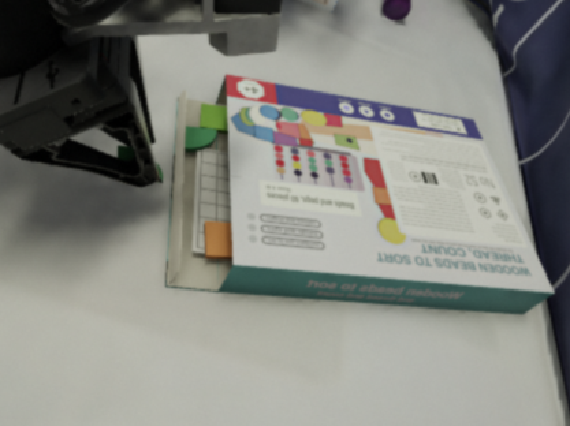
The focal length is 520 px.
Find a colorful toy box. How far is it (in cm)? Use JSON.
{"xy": [293, 223], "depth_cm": 31.8}
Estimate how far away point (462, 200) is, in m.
0.376
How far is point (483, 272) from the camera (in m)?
0.336
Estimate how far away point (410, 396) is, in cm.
30.4
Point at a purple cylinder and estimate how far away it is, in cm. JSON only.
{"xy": [401, 3], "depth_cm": 56.8}
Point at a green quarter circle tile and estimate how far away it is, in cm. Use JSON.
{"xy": [196, 142], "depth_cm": 36.9}
